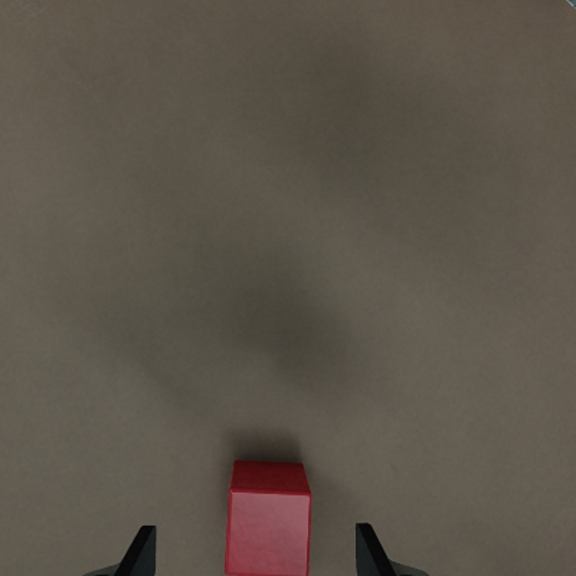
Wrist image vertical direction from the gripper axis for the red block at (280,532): Down.
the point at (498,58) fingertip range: 36.6 cm.
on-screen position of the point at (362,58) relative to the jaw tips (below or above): Above.
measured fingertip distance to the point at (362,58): 32.4 cm.
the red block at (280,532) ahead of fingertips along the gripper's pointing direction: 5.2 cm.
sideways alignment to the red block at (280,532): 1.3 cm right.
